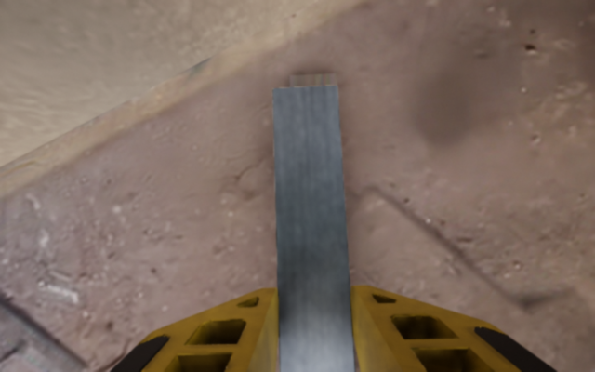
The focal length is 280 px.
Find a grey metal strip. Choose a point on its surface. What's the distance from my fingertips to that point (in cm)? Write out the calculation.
Where the fingertips would meet: at (314, 300), depth ≈ 9.1 cm
Grey metal strip: at (320, 305), depth ≈ 9.0 cm
Forward = object depth - fingertip depth = 9.0 - 9.1 = -0.1 cm
Right of the fingertips ≈ 0.2 cm
Down from the fingertips ≈ 0.1 cm
Straight-line distance = √(forward² + right² + down²) = √((-0.1)² + 0.2² + 0.1²) = 0.2 cm
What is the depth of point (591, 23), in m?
0.15
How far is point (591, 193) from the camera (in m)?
0.14
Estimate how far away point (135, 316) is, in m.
0.13
